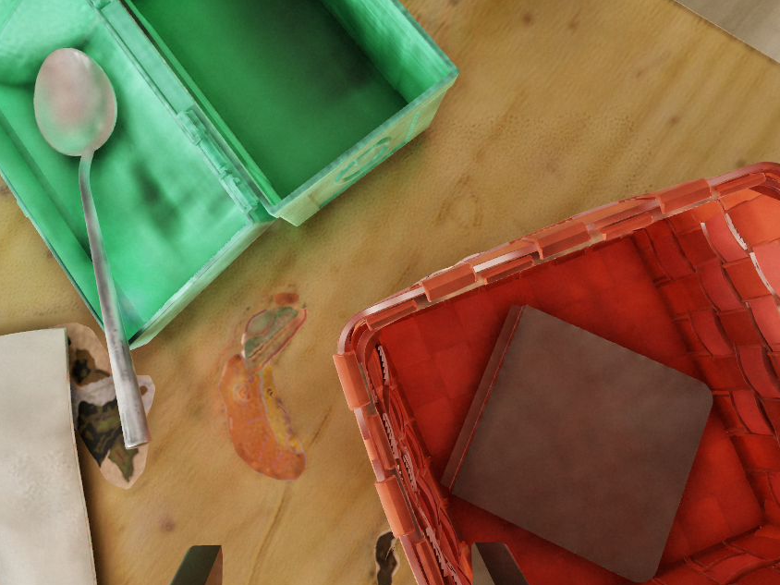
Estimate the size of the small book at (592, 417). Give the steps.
Actual span ≈ 7.0 cm
Edge pixels: (540, 536), (623, 347)
Span in pixels = √((623 - 540)² + (536 - 347)²) = 206 px
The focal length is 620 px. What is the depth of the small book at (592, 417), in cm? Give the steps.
Depth = focal length × actual span / span in pixels = 620 × 7.0 / 206 = 21.1 cm
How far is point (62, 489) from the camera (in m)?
0.228
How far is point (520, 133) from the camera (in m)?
0.257
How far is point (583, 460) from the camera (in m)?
0.213
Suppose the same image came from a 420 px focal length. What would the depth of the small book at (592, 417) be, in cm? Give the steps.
Depth = focal length × actual span / span in pixels = 420 × 7.0 / 206 = 14.3 cm
